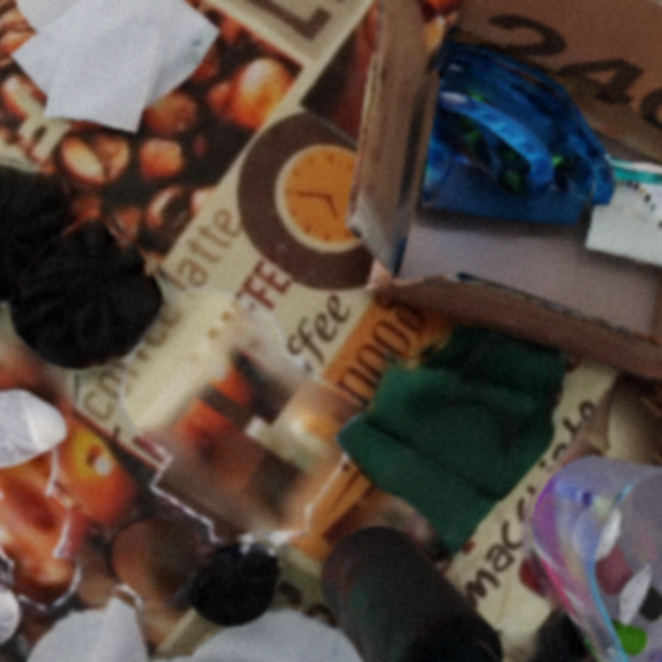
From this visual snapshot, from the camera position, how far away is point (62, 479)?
0.826 ft

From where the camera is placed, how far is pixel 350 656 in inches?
10.97

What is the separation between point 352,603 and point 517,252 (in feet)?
0.569

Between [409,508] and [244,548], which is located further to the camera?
[409,508]

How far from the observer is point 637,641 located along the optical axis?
0.299 meters

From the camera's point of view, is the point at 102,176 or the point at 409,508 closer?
the point at 102,176

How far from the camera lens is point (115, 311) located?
250mm

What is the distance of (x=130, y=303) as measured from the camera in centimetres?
25.1

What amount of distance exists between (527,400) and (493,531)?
0.065m

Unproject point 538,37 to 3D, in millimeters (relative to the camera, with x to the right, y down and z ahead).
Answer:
(95, -123, 247)

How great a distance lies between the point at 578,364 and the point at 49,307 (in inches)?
9.88

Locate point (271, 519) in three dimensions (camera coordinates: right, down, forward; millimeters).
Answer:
(-24, 83, 272)

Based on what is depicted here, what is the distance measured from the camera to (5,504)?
9.67 inches

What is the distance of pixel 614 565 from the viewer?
0.954 ft

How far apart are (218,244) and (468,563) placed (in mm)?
192

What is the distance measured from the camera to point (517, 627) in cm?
30.1

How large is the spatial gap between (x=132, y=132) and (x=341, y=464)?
6.84 inches

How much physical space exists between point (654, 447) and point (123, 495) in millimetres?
276

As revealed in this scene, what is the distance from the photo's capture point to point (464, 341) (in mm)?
289

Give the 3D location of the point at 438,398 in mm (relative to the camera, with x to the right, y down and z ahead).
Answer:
(49, 30, 282)
